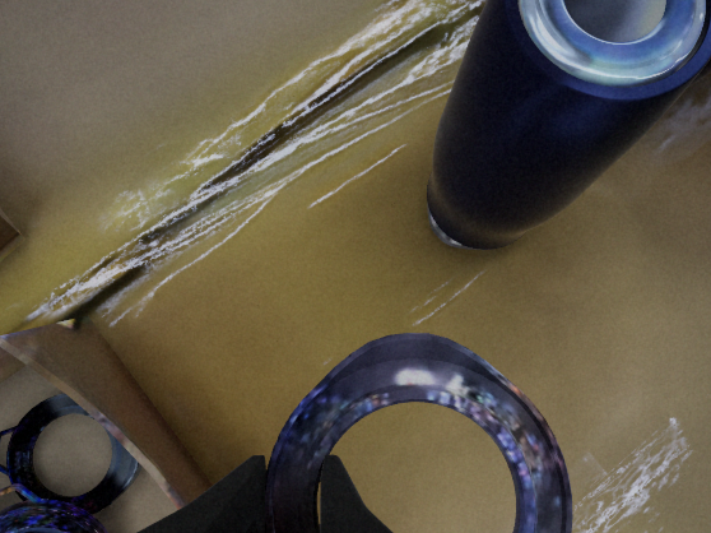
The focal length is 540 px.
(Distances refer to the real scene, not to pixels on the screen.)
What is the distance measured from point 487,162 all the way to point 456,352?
128 mm

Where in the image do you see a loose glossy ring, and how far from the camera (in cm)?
(398, 365), 12.7 cm

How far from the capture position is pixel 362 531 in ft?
0.249

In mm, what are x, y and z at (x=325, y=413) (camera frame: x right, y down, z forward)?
(-7, 35, 124)

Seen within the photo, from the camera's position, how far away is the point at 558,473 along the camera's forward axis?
0.395 ft

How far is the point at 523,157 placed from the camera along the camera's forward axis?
214 mm

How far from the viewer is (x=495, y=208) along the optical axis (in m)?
0.261

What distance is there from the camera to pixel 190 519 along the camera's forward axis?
0.263 ft

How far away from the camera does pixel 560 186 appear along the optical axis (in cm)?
23.1

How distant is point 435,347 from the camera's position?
126mm

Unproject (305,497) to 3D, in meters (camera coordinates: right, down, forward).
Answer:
(-0.011, 0.052, 0.116)

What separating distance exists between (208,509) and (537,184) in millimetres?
189

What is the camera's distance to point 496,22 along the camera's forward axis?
189 millimetres
